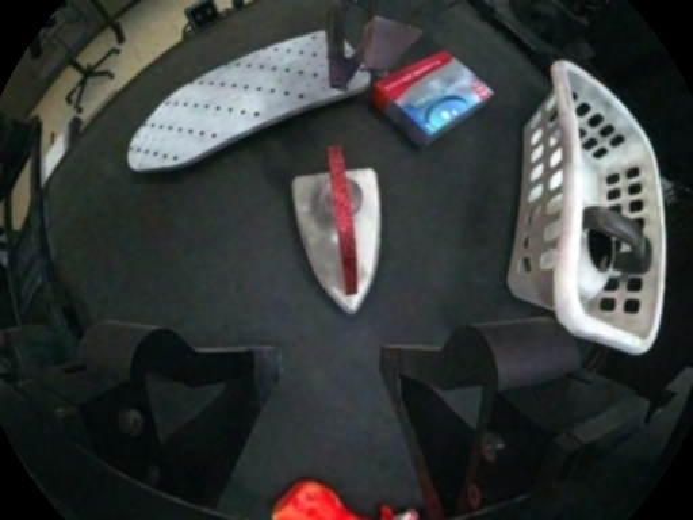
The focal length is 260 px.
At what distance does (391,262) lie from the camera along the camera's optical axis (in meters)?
0.237

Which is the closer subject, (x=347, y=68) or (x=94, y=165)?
(x=347, y=68)

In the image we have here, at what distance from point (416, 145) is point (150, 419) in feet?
0.924

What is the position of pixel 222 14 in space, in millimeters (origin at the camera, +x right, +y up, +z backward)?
(-204, 404, -264)

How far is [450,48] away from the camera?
0.870 feet

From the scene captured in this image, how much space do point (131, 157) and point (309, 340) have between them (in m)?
0.278

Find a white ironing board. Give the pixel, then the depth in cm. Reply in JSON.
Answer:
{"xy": [271, 95], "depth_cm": 21.8}

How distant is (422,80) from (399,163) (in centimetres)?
9.9

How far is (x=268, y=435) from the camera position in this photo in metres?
0.218

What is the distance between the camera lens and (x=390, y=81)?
223 millimetres

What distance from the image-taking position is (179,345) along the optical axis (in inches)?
1.79

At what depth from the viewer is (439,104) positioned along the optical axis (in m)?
0.222

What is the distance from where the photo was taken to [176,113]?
0.215m

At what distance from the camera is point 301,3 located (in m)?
0.268

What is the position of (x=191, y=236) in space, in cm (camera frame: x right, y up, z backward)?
(-15.6, 2.4, -23.3)

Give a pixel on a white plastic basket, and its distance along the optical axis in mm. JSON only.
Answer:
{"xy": [548, 169], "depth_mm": 186}

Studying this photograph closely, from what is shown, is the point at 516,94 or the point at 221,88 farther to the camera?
the point at 516,94

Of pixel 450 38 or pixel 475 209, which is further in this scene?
pixel 450 38

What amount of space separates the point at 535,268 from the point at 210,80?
0.376 m
